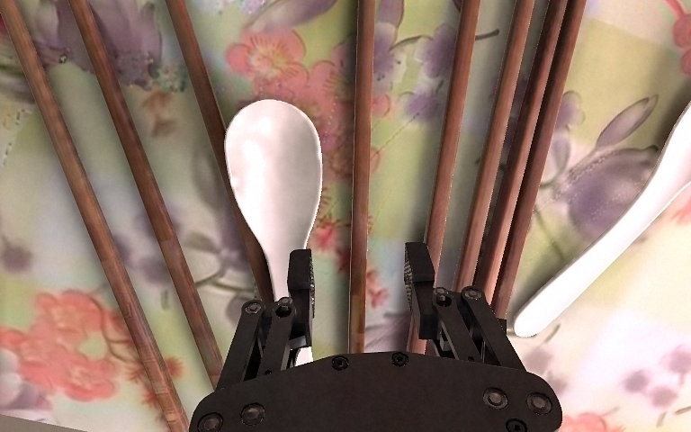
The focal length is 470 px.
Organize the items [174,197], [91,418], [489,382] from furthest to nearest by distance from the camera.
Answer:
[91,418], [174,197], [489,382]

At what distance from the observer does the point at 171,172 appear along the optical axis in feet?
0.668

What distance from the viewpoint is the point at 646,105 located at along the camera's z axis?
20.2cm

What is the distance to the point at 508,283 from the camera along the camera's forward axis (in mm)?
218

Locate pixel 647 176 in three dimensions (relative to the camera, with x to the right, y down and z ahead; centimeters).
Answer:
(13.6, -1.8, 21.3)

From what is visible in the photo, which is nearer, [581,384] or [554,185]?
[554,185]

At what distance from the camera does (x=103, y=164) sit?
0.660 feet

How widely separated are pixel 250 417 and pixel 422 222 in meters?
0.125

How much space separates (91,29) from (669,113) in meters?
0.239

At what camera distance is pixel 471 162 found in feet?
0.680

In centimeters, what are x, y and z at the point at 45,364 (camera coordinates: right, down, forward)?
(-14.7, 7.3, 23.2)

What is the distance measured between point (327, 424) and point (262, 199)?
0.362 feet

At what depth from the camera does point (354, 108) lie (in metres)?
0.195

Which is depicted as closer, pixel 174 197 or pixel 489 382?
pixel 489 382

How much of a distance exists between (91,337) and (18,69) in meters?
0.124

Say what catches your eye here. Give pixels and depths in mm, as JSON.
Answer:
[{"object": "white spoon", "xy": [282, 164], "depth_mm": 199}, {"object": "brown chopstick", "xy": [518, 18], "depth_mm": 182}]

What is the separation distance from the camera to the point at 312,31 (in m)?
0.187

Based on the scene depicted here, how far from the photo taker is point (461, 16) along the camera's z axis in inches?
7.23
